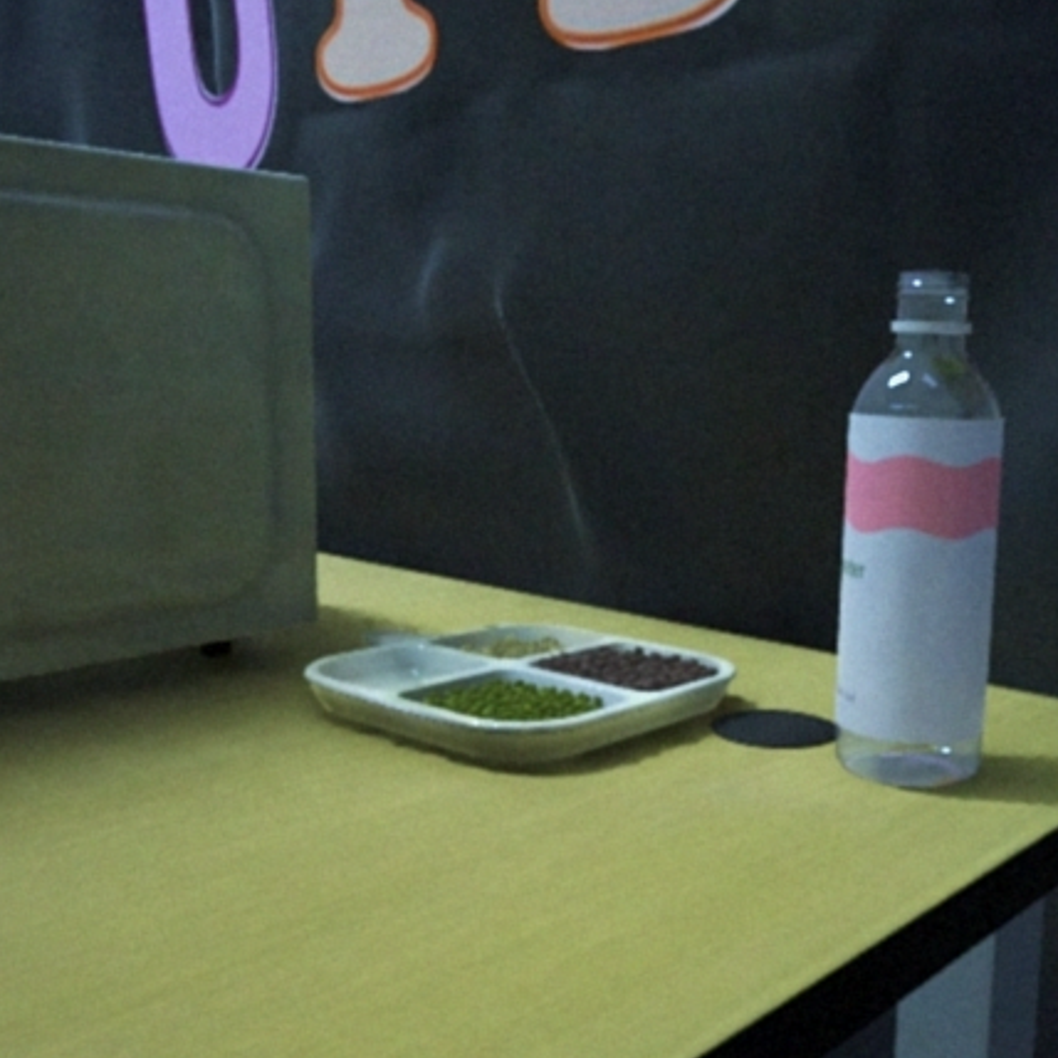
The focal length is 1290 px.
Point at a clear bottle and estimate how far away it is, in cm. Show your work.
Position in the image: (935, 416)
Endpoints: (908, 785), (933, 272)
Apparent size = √((933 − 908)² + (785 − 272)²) = 514 px
True size ≈ 20.3 cm
Depth = focal length × true size / apparent size = 1290 × 20.3 / 514 = 50.9 cm
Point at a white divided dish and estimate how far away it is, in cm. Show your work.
Position in the image: (433, 661)
Endpoints: (314, 692), (726, 692)
Apparent size = 726 − 314 = 412 px
True size ≈ 18.7 cm
Depth = focal length × true size / apparent size = 1290 × 18.7 / 412 = 58.6 cm
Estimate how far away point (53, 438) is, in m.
0.57
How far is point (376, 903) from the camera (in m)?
0.40
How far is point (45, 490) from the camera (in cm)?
57.3
